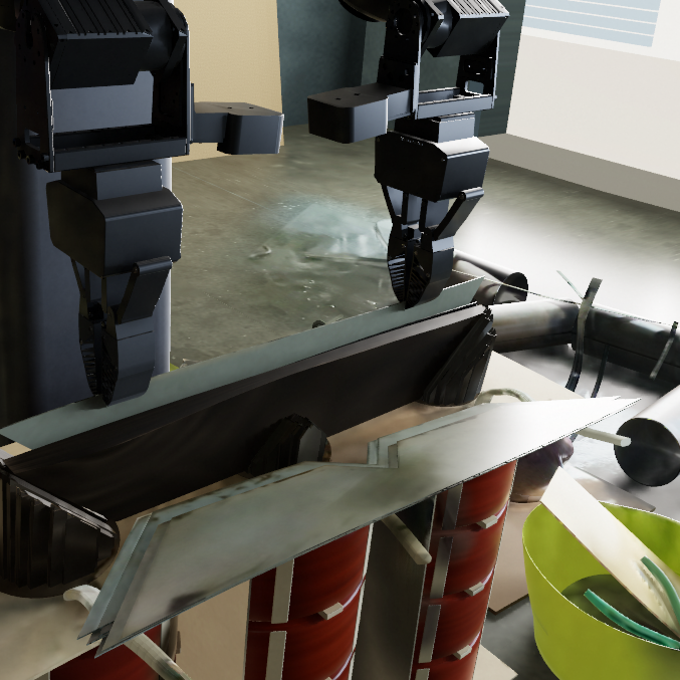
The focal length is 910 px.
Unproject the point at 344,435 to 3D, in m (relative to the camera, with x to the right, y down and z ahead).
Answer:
(0.003, 0.081, 0.786)

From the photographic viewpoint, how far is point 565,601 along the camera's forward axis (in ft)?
3.707

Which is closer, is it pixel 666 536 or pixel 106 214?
pixel 106 214

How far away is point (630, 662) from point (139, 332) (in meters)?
0.794

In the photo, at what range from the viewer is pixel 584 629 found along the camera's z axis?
1119mm

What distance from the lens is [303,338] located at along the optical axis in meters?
0.731

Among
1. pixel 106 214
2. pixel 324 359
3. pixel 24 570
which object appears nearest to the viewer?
pixel 106 214

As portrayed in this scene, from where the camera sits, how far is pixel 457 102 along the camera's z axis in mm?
723

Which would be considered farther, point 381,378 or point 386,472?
point 381,378

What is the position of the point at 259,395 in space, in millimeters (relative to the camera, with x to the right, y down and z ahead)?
(-61, 42, 696)

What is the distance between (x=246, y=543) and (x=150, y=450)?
0.383ft

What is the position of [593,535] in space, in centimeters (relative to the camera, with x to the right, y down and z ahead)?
(33.2, 25.6, 122.8)

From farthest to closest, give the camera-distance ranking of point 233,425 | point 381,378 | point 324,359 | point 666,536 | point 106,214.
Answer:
1. point 666,536
2. point 381,378
3. point 324,359
4. point 233,425
5. point 106,214

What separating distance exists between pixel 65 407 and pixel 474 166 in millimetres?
371

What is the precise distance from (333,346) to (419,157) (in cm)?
17.0

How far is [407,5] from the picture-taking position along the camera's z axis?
67.2cm

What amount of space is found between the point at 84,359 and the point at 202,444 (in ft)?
0.359

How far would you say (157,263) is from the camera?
545 millimetres

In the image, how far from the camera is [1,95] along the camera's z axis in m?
0.740

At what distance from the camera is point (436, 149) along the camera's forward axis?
713 mm

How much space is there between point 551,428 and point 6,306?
0.492 metres

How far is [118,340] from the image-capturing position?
1.898 ft

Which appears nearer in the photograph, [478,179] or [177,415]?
[177,415]
